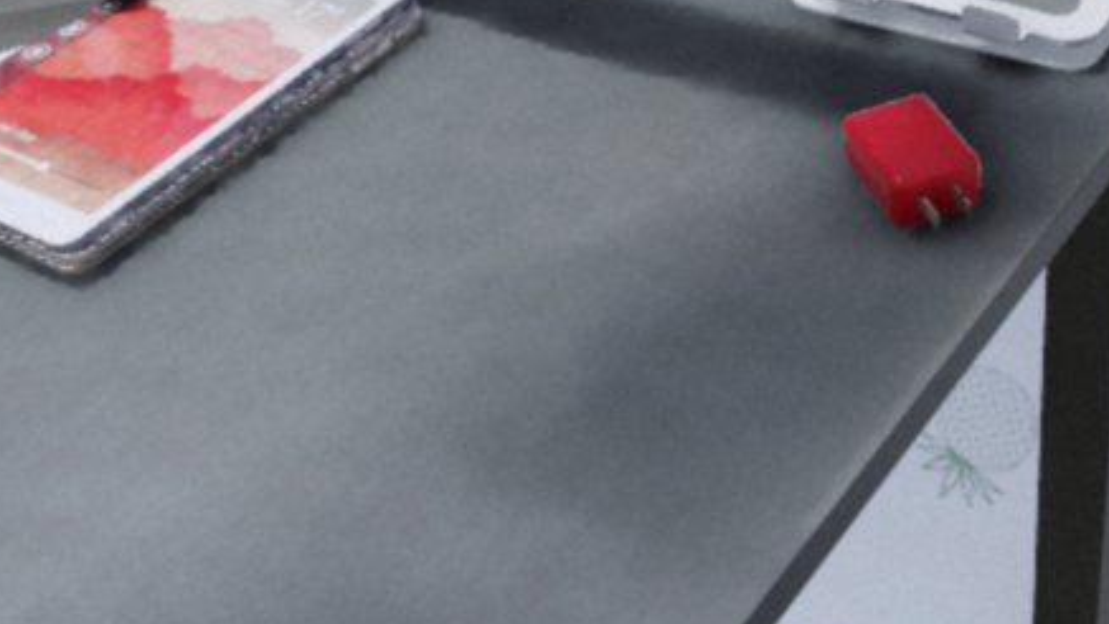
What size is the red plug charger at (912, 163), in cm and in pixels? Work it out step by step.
Real size ≈ 3.9 cm
Endpoints: (871, 195), (956, 131)
Size in pixels = √((956 − 871)² + (195 − 131)²) = 106 px
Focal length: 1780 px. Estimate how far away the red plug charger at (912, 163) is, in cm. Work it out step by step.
Depth = focal length × real size / size in pixels = 1780 × 3.9 / 106 = 65.5 cm
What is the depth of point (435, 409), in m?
0.598
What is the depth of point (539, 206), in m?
0.677
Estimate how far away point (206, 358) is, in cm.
62.7
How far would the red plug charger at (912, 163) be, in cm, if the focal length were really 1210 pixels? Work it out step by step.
Depth = focal length × real size / size in pixels = 1210 × 3.9 / 106 = 44.5 cm
